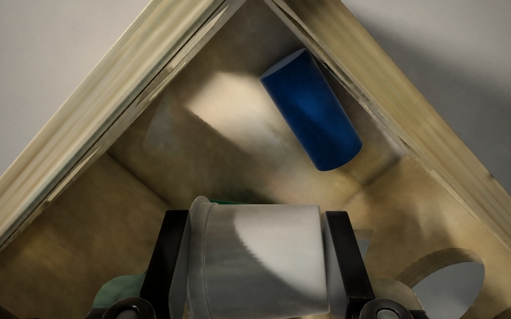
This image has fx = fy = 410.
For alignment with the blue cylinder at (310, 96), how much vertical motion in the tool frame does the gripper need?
Up: 2.0cm.
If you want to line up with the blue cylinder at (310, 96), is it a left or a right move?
Right.
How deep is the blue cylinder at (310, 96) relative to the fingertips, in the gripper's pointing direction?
Approx. 7.6cm.
